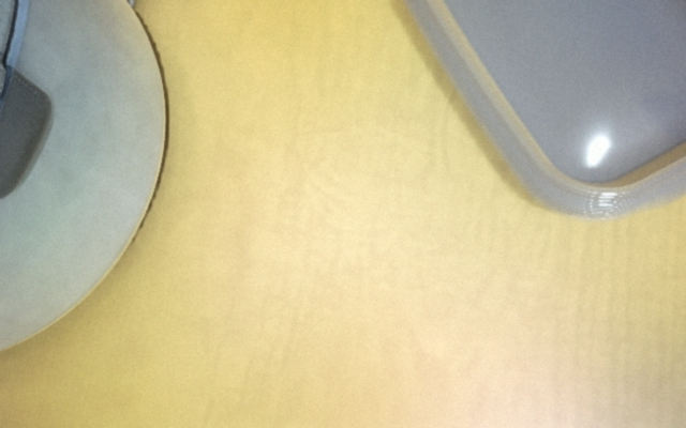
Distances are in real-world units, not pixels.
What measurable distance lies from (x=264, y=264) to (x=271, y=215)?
0.03m

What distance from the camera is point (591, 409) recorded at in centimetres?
49.3

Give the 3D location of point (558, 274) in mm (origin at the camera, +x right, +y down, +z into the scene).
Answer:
(120, 34, 511)

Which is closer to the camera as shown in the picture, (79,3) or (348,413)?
(79,3)

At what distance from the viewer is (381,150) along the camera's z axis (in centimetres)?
54.0

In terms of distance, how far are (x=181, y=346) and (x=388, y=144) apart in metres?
0.17

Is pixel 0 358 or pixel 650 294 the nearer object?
pixel 650 294

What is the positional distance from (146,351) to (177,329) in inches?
0.87

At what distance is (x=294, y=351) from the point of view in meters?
0.52

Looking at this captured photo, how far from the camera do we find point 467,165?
0.53m

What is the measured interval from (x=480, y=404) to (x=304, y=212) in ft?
0.48

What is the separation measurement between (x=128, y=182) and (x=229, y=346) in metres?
0.11

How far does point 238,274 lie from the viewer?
53.5cm

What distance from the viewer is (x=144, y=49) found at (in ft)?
1.67

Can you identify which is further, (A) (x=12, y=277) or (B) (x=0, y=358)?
(B) (x=0, y=358)

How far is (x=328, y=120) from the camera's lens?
1.800 ft

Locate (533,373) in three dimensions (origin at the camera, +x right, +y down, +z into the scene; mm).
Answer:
(104, 87, 501)

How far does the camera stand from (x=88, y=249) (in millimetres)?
475

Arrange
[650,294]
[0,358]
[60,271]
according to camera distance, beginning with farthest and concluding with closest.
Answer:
[0,358] → [650,294] → [60,271]

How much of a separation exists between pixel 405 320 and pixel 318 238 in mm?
69

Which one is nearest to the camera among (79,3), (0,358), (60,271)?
(79,3)

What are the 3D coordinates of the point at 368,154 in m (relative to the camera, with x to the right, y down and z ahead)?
(0.015, -0.035, 0.541)

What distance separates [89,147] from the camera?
433 millimetres
